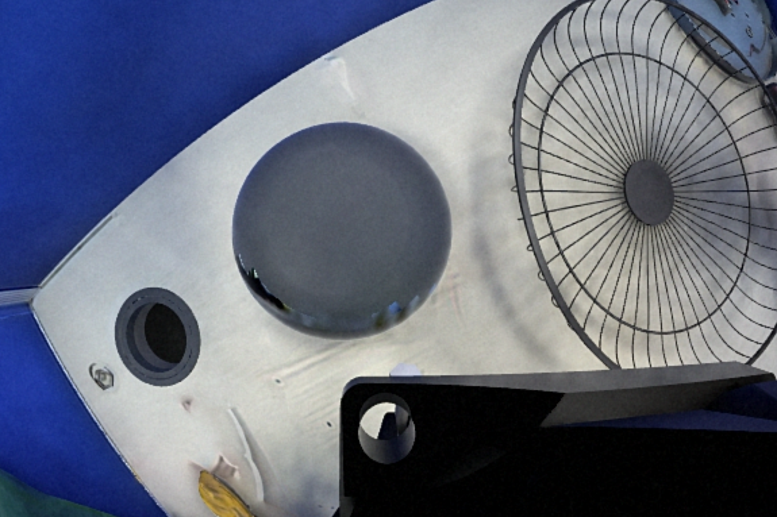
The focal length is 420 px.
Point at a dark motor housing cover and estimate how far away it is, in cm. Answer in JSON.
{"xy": [308, 255], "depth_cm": 16.0}
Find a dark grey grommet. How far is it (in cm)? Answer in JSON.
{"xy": [124, 331], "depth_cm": 28.8}
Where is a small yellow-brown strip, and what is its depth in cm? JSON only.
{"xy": [214, 497], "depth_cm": 28.6}
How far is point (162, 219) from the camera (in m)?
0.277
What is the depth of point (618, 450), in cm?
1.7
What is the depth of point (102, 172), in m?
0.219
